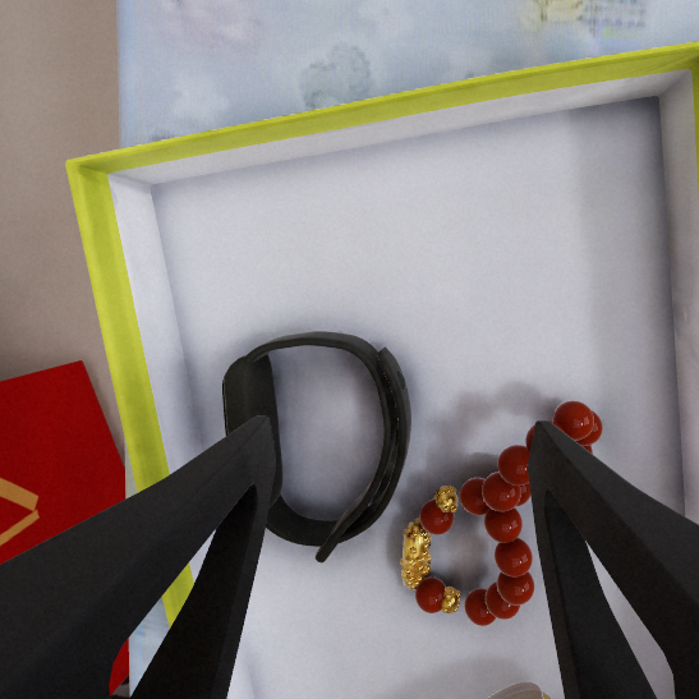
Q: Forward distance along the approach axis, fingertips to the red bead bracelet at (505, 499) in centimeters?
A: approximately 0.8 centimeters
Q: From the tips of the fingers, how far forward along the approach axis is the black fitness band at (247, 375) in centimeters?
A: approximately 3.7 centimeters
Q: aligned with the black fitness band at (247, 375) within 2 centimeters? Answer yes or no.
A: no
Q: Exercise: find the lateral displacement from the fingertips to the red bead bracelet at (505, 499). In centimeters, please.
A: 2.7 centimeters right
